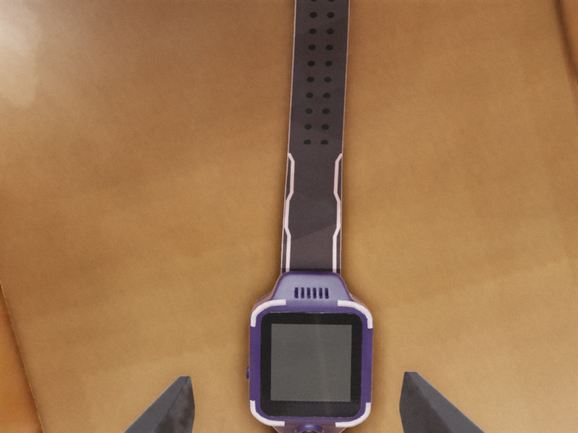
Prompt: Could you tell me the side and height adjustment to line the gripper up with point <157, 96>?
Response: 4.9 cm left and 7.2 cm up to line up with point <157, 96>.

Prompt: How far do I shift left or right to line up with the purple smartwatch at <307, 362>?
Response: 0.4 cm right to line up with the purple smartwatch at <307, 362>.

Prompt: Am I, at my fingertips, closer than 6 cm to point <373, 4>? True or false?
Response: false

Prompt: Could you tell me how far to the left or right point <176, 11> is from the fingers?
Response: 4.2 cm left to line up with point <176, 11>.

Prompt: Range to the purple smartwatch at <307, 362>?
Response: 11.8 cm, roughly.

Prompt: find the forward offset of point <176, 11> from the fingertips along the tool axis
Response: 7.3 cm ahead.

